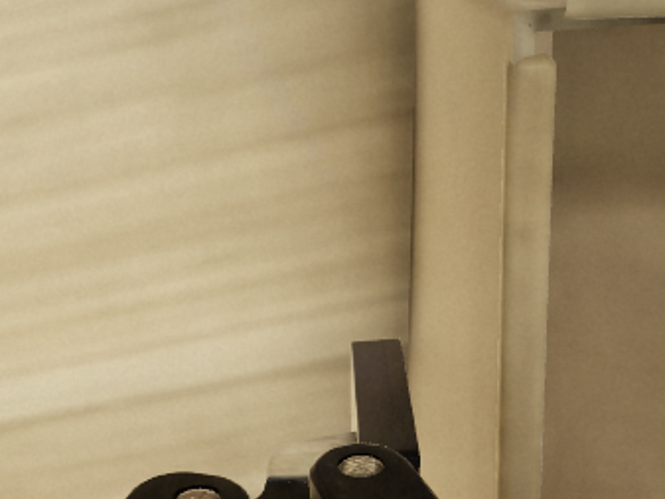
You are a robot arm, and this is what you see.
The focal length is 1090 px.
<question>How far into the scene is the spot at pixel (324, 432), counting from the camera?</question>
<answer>about 28.5 centimeters</answer>
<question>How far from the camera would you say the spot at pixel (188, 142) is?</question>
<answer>about 26.0 centimeters</answer>
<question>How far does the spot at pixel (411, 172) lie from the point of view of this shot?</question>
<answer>about 26.4 centimeters</answer>
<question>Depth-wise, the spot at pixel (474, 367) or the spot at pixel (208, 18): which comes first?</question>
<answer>the spot at pixel (474, 367)</answer>
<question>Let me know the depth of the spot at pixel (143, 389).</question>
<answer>about 28.0 centimeters</answer>
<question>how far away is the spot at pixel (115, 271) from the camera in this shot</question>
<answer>about 27.0 centimeters</answer>
